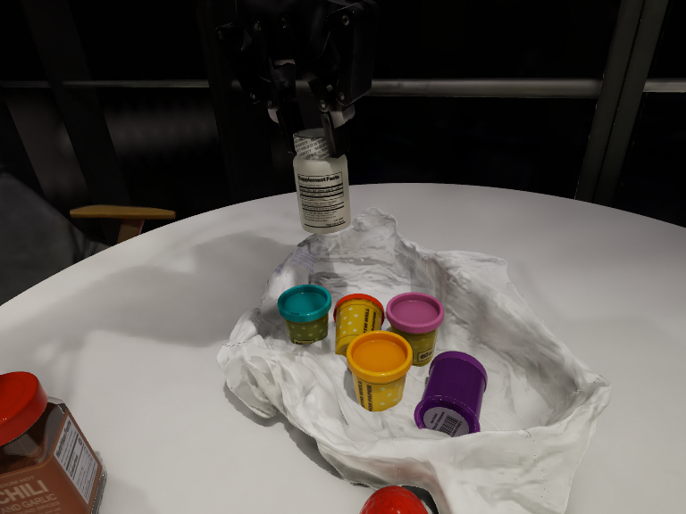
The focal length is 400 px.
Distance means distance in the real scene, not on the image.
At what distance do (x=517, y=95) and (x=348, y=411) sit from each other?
0.763 metres

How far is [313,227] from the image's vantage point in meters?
0.349

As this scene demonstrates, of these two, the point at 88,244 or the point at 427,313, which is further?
the point at 88,244

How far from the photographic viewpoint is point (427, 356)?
14.10 inches

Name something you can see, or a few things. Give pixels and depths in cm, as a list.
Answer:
- white supplement bottle (322, 191): 33.1 cm
- purple container (460, 410): 27.3 cm

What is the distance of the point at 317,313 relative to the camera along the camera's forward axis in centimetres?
35.7

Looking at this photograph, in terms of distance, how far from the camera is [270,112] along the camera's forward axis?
33.4 centimetres

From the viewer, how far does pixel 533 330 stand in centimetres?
31.2

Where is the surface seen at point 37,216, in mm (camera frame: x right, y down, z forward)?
(-999, -133, 1302)

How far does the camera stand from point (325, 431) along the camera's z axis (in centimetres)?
26.5

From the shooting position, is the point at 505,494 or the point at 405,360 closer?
the point at 505,494

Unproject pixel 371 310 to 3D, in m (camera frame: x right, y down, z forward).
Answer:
(0.027, 0.050, 0.377)

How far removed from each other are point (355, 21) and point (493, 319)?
248 mm

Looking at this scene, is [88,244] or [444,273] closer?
[444,273]

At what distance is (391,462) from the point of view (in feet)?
0.792

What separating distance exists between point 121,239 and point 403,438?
1402 millimetres

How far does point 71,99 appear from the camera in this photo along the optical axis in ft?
5.732

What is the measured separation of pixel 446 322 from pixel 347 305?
96mm
